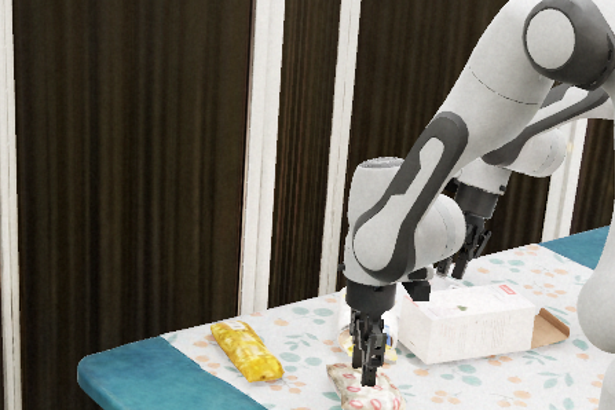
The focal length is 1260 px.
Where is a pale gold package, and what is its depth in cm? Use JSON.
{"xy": [350, 383], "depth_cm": 190.1}
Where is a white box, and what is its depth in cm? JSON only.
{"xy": [495, 306], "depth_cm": 207.9}
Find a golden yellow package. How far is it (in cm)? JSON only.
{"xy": [264, 368], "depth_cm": 194.4}
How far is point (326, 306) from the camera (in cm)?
222.8
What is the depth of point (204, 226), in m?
2.470
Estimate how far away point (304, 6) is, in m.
2.544
